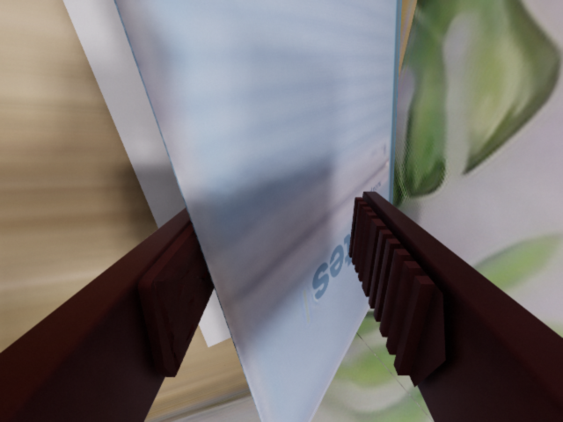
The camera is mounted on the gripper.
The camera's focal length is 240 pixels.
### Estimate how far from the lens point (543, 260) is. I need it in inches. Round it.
5

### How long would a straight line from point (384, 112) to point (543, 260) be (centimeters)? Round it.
12

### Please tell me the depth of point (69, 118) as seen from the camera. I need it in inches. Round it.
4

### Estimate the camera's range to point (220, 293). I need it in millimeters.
59

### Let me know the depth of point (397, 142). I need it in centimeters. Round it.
20

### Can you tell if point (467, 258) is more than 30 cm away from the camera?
No.

